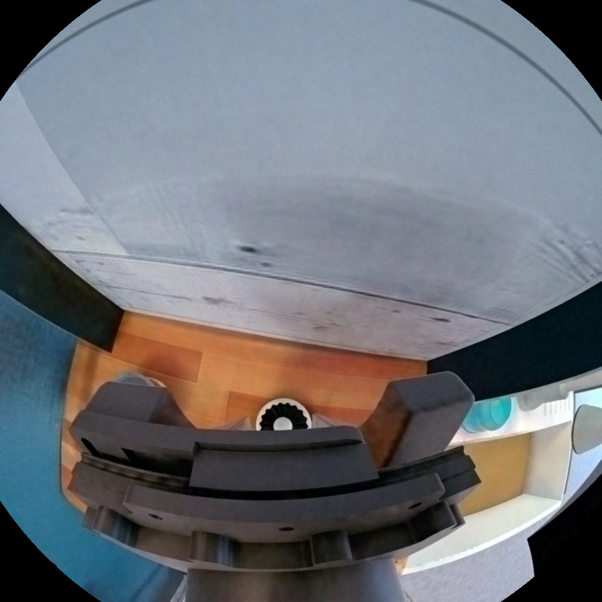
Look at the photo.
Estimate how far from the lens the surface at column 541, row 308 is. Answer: roughly 0.090 metres
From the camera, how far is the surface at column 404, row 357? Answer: roughly 0.224 metres
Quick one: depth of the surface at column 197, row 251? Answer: roughly 0.100 metres
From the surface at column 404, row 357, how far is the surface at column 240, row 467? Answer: roughly 0.223 metres
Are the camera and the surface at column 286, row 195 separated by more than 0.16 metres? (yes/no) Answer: no
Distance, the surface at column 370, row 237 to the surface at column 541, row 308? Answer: roughly 0.111 metres
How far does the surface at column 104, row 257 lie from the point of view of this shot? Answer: roughly 0.113 metres
